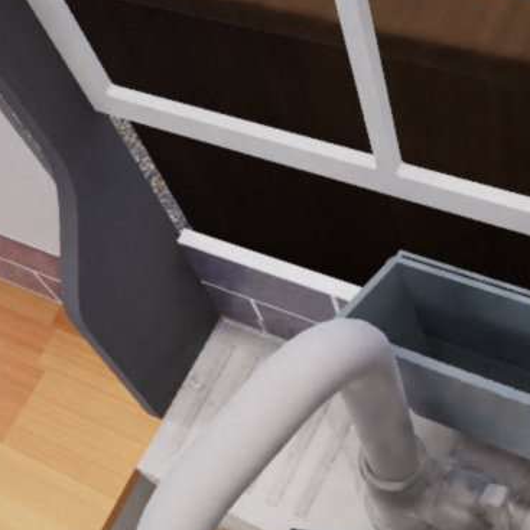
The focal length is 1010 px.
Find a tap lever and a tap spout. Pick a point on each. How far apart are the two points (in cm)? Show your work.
Tap lever: at (471, 520), depth ≈ 49.7 cm
Tap spout: at (249, 415), depth ≈ 34.8 cm
Offset in the image plane ≈ 13.6 cm
Depth offset = 49.7 − 34.8 = 14.9 cm
Straight-line distance = √(offset in the image plane² + depth offset²) = √(13.6² + 14.9²) = 20.2 cm
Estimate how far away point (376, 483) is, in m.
0.50
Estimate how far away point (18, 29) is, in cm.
40.7
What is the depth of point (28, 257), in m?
0.63
